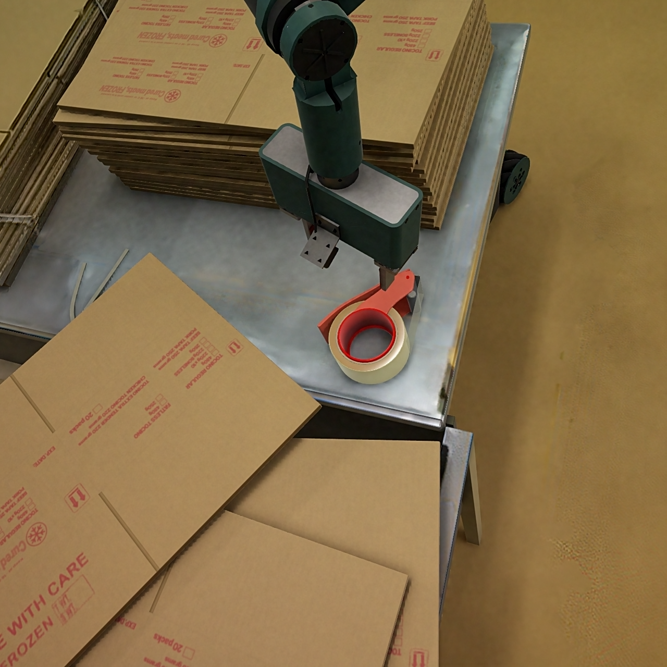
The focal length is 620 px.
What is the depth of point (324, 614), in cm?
63.5
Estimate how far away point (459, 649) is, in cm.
130.2
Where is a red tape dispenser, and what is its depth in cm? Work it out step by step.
Pixel: (398, 299)
Endpoints: (334, 358), (420, 311)
Apparent span = √((420 - 334)² + (358 - 311)²) = 98 px
Physical span ≈ 13.3 cm
Distance = focal length × physical span / apparent span = 620 × 13.3 / 98 = 84.1 cm
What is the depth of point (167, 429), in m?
0.756
